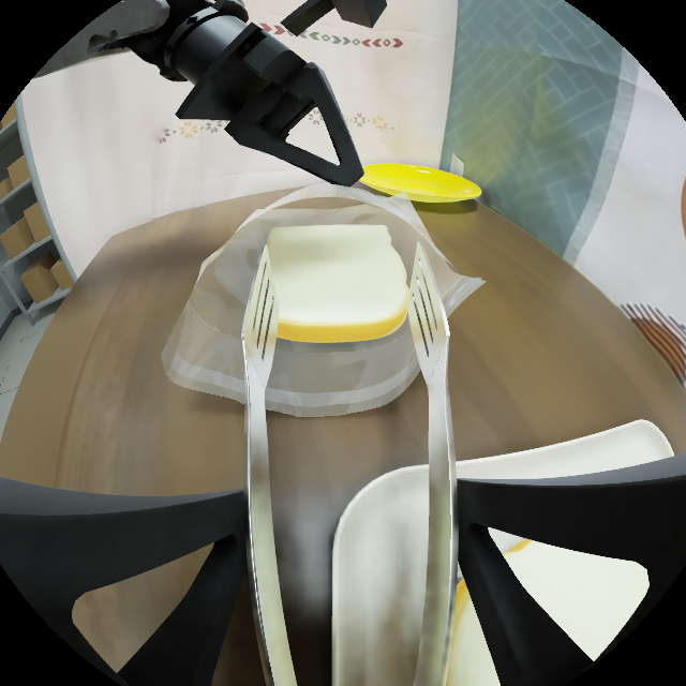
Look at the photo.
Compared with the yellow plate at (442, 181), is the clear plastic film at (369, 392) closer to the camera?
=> yes
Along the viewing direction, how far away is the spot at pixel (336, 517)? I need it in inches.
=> 4 in
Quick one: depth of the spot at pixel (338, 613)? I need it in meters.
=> 0.06 m
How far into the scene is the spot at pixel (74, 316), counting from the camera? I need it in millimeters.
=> 190 mm
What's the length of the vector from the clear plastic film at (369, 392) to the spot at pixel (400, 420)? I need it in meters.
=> 0.02 m
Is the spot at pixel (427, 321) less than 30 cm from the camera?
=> yes
